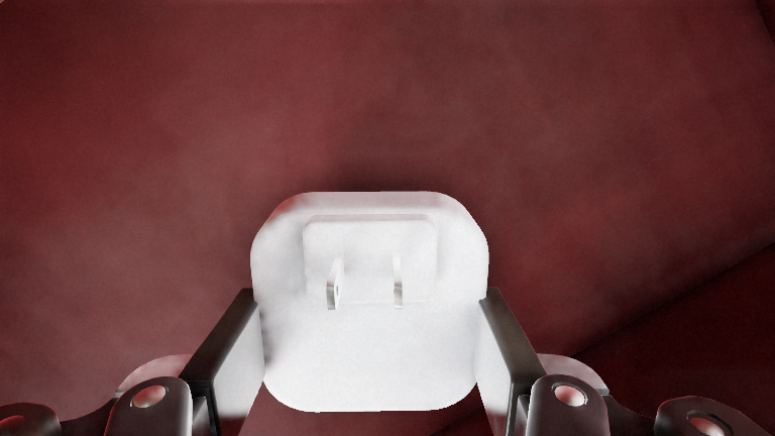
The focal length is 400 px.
Prompt: With the gripper opened to 10 centimeters, will the white power adapter fit between the fingers?
Response: yes

Prompt: The white power adapter is how far from the camera, in cm?
Response: 9.2 centimeters

